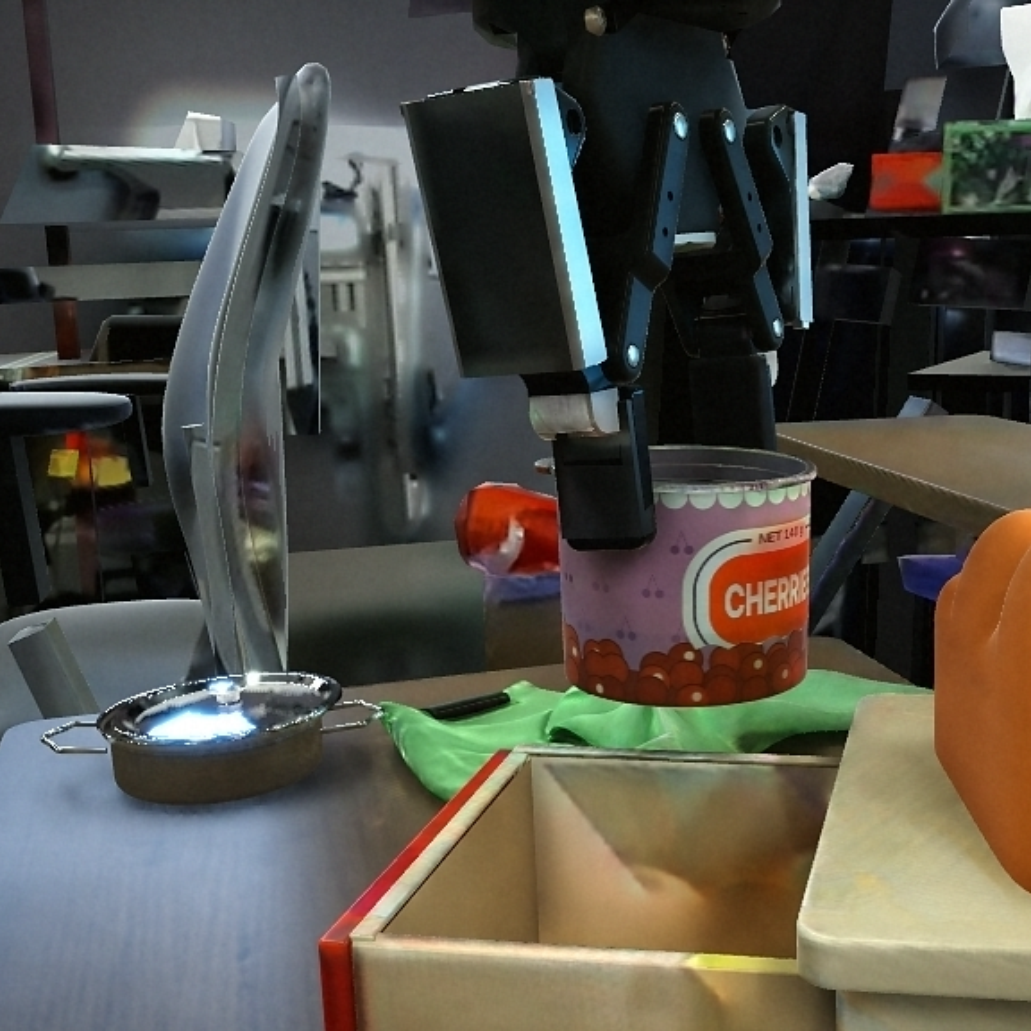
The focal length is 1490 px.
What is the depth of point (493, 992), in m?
0.292
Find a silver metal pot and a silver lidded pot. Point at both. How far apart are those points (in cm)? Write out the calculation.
Silver metal pot: pixel (242, 756), depth ≈ 62.9 cm
Silver lidded pot: pixel (272, 707), depth ≈ 65.8 cm
Gap in the image plane ≈ 1.7 cm
Depth gap = 65.8 − 62.9 = 2.9 cm
Distance = √(gap in the image plane² + depth gap²) = √(1.7² + 2.9²) = 3.4 cm
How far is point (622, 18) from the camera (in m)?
0.333
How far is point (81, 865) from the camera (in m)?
0.573
